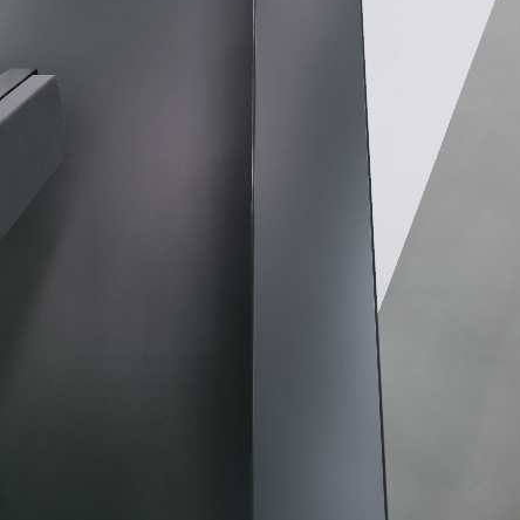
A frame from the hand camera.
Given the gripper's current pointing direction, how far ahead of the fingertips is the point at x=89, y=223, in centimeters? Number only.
0.9
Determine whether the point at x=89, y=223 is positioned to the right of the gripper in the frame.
no
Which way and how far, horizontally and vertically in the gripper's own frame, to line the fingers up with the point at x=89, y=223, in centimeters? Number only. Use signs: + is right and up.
(-3.5, -2.2)
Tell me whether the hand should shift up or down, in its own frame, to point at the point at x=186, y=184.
down
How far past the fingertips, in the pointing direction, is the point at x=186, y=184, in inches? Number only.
0.5
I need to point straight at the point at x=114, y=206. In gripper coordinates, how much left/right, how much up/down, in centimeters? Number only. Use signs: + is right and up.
(-3.2, -2.0)
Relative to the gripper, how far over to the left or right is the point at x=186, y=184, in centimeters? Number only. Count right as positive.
-1.9
